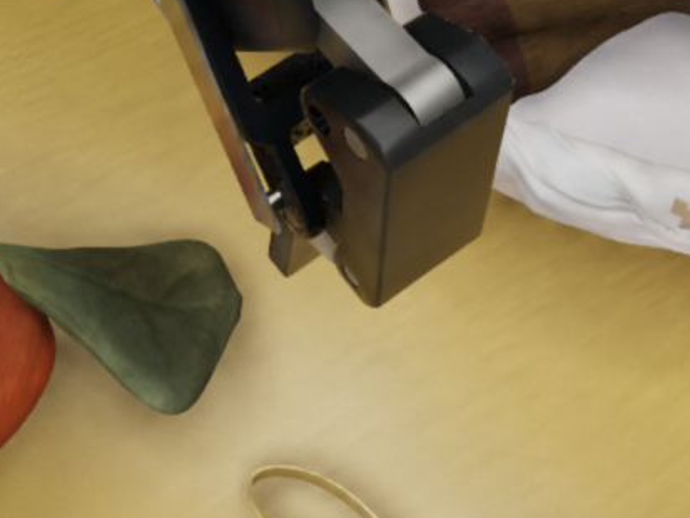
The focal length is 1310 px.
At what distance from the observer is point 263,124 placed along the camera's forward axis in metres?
0.238

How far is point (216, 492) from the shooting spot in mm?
412

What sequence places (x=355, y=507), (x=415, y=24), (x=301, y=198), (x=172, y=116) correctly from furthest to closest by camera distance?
(x=172, y=116) → (x=355, y=507) → (x=301, y=198) → (x=415, y=24)

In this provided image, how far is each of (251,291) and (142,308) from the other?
49 mm

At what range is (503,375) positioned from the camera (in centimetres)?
43.5

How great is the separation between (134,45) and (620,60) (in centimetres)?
17.8

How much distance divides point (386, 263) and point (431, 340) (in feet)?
0.696

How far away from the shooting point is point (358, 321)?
43.7 cm

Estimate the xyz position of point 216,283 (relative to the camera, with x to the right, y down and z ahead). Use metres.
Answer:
(-0.041, 0.008, 0.420)

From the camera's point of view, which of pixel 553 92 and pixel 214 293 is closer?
pixel 214 293

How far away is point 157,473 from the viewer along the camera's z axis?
16.22 inches

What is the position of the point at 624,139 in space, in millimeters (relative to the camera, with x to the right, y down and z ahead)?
(101, -43, 467)

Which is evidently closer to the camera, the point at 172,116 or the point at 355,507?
the point at 355,507

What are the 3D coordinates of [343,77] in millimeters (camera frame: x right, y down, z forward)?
(0, -29, 207)

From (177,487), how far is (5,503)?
2.04 inches

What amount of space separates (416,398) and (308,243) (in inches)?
6.16

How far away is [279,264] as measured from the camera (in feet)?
0.960

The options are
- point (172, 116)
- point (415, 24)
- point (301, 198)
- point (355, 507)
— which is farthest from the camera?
point (172, 116)

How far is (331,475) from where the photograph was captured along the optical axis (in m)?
0.417

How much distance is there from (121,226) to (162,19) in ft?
0.272

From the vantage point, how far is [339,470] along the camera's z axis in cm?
41.8

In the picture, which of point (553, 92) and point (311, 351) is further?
point (553, 92)

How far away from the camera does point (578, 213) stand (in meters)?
0.380
